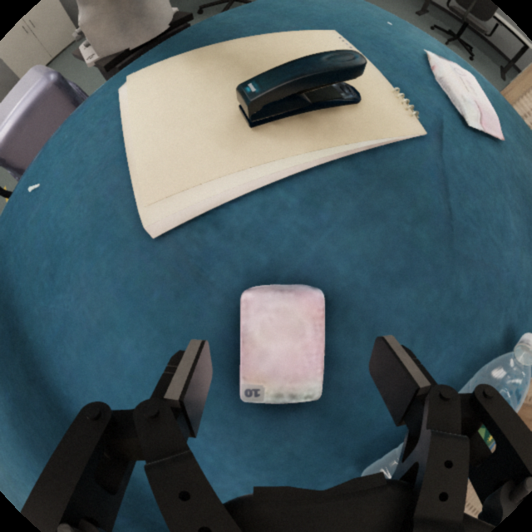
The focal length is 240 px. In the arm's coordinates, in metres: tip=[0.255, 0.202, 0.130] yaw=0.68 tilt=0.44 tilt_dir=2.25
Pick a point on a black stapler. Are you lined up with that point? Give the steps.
Black stapler: pixel (277, 86)
Where the gripper would land: (286, 339)
Offset right in the picture: about -0.004 m
Offset up in the picture: about 0.182 m
Picture right, in the arm's axes = (cos(yaw), sin(yaw)) = (cos(0.68), sin(0.68)) = (0.778, 0.629)
Picture up, in the arm's axes = (-sin(yaw), cos(yaw)) = (-0.629, 0.778)
Move = offset right * picture right + offset up * picture up = -0.004 * (0.778, 0.629) + 0.182 * (-0.629, 0.778) = (-0.118, 0.139) m
Goal = tip + move = (0.255, 0.202) + (-0.118, 0.139) = (0.137, 0.341) m
Length of the move = sqrt((-0.118)^2 + 0.139^2) = 0.182 m
Lined up (within 0.02 m)? 0.182 >= 0.02, so no
